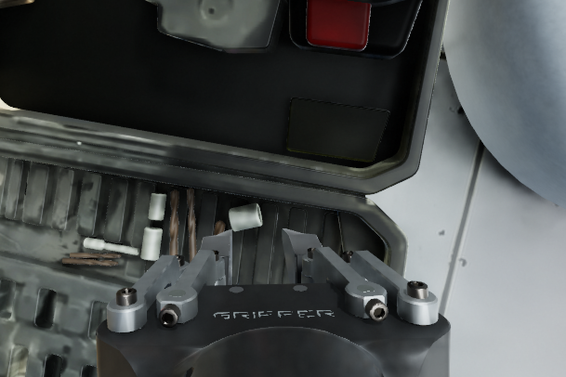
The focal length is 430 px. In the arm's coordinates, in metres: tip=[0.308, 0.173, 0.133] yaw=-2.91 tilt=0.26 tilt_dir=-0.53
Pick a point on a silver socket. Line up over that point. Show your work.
Silver socket: at (244, 213)
Going straight down, the gripper lands at: (266, 227)
Error right in the image ≈ -0.011 m
Error up in the image ≈ 0.010 m
Image right, in the arm's axes = (cos(yaw), sin(yaw)) = (cos(-2.91), sin(-2.91)) = (-0.973, -0.230)
Image up, in the arm's axes = (-sin(yaw), cos(yaw)) = (0.230, -0.973)
Move = error right × image right + error up × image up = -0.011 × (-0.973, -0.230) + 0.010 × (0.230, -0.973) = (0.013, -0.007) m
New position = tip + move = (0.308, 0.173) + (0.013, -0.007) = (0.321, 0.166) m
Length of the move = √(0.013² + (-0.007)²) = 0.015 m
Lined up before moving (within 0.02 m)? 0.015 < 0.02, so yes
